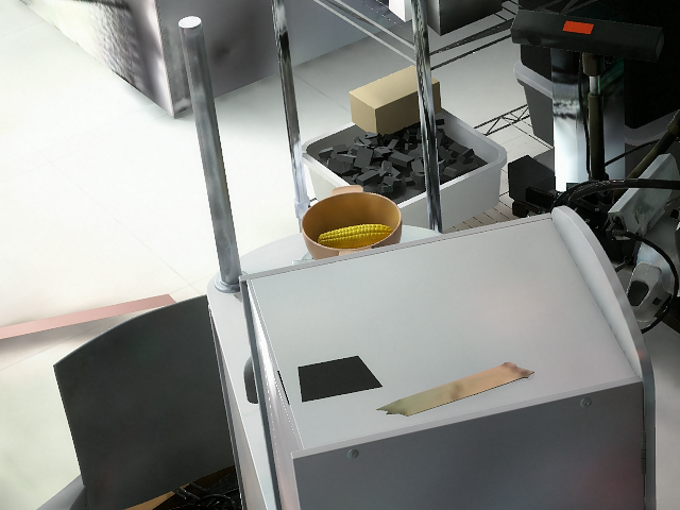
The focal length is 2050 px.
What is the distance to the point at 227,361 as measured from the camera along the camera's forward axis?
7.653ft

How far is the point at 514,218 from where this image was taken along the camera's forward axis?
13.463ft

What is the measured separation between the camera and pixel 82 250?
415.5cm

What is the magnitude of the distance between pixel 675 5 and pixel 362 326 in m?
2.12

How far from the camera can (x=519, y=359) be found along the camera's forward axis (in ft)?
5.54

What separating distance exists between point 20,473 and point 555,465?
2064mm

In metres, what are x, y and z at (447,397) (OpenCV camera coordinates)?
(0.087, 0.116, 1.656)

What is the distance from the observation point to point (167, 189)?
4.31 m

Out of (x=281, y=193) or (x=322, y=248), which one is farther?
(x=281, y=193)

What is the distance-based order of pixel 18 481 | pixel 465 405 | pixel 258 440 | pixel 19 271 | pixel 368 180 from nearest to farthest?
pixel 465 405 < pixel 258 440 < pixel 18 481 < pixel 368 180 < pixel 19 271

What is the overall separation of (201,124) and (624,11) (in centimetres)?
154.6

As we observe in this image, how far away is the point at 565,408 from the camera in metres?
1.64

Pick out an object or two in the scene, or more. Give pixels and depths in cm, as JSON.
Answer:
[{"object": "flat panel", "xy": [595, 268], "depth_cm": 172.4}, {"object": "play kitchen", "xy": [381, 407], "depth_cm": 165.4}]

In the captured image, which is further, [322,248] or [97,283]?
[97,283]

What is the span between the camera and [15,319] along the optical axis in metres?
3.98

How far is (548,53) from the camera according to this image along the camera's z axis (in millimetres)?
3937

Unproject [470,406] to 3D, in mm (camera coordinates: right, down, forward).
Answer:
(105, 122, 1646)

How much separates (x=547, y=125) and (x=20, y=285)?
1093 mm
